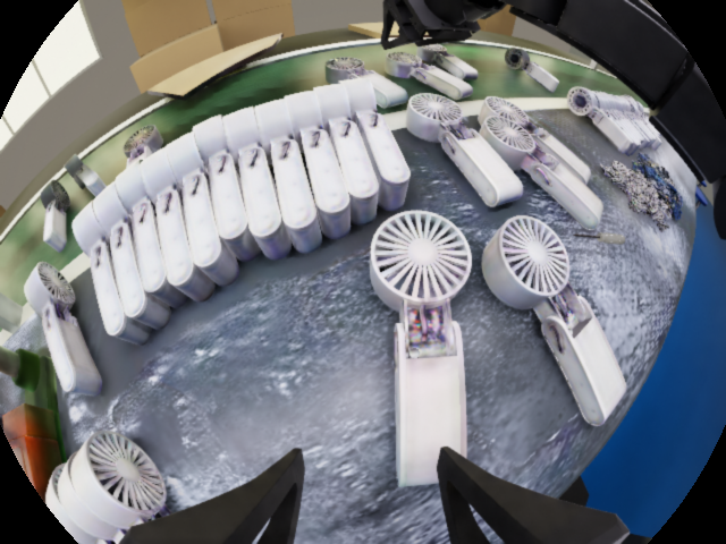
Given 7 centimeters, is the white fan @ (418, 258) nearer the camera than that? No
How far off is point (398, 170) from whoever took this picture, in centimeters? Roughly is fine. Its depth is about 20 centimeters.
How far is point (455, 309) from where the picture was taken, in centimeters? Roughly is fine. 19 centimeters or so.
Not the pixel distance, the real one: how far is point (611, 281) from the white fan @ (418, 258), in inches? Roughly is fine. About 9 inches.
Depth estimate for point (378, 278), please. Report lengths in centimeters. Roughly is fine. Depth: 16 centimeters.
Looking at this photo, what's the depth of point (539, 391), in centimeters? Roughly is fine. That's 15 centimeters.
